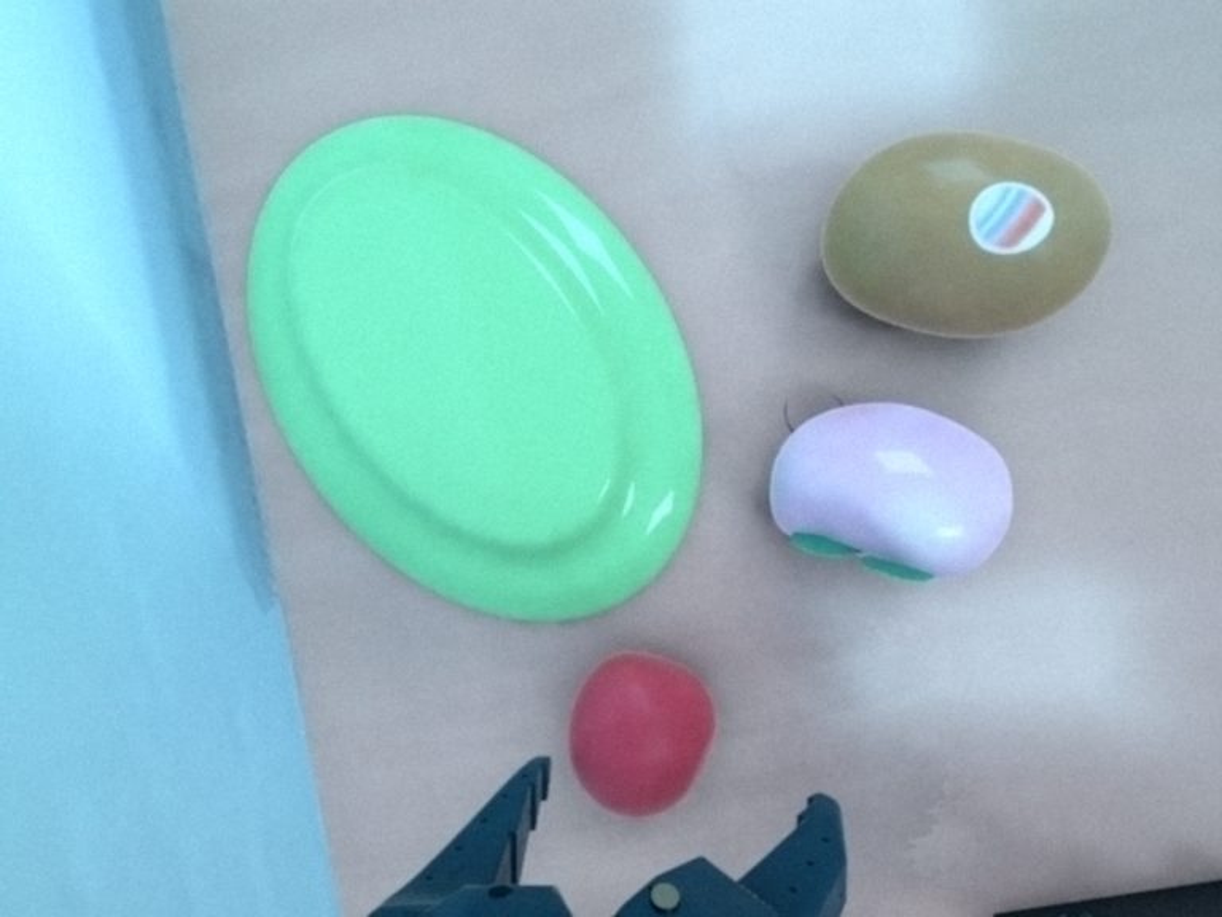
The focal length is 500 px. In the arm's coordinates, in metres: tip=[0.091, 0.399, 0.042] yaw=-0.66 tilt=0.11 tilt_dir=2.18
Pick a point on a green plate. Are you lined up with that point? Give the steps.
Green plate: pixel (482, 403)
Going straight down, the gripper lands at: (611, 707)
Error right in the image ≈ -0.047 m
Error up in the image ≈ 0.118 m
Image right, in the arm's axes = (cos(yaw), sin(yaw)) = (cos(-0.66), sin(-0.66)) = (0.790, -0.613)
Image up, in the arm's axes = (-sin(yaw), cos(yaw)) = (0.613, 0.790)
Move = error right × image right + error up × image up = -0.047 × (0.790, -0.613) + 0.118 × (0.613, 0.790) = (0.035, 0.122) m
Target = tip + move = (0.091, 0.399) + (0.035, 0.122) = (0.126, 0.521) m
Distance to move = √(0.035² + 0.122²) = 0.127 m
Lined up (within 0.02 m)? 0.127 ≥ 0.02, so no
